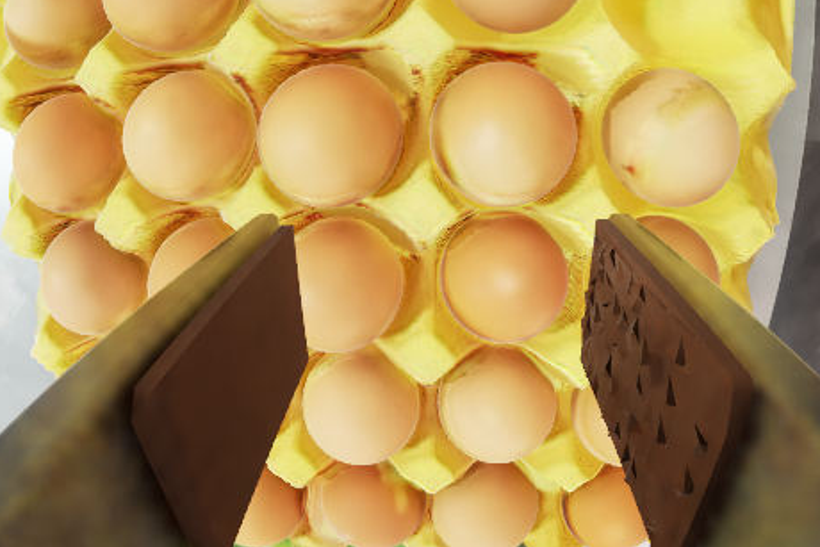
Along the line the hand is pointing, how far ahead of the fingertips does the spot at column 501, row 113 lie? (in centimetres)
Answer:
Roughly 6.1 centimetres ahead of the tips.
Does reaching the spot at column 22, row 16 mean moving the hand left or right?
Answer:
left
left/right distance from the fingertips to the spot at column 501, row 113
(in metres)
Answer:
Close to 0.014 metres right.
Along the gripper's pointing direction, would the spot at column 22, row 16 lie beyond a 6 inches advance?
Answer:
no
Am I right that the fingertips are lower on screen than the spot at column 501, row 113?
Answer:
Yes.
